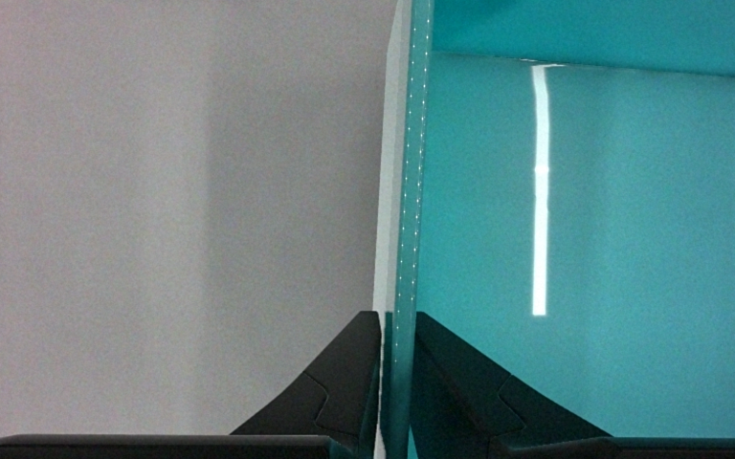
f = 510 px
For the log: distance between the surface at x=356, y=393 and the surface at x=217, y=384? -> The straight-line distance between the surface at x=356, y=393 and the surface at x=217, y=384 is 15.4 cm.
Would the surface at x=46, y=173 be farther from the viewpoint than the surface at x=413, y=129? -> yep
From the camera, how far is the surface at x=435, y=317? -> The depth of the surface at x=435, y=317 is 18.2 cm.
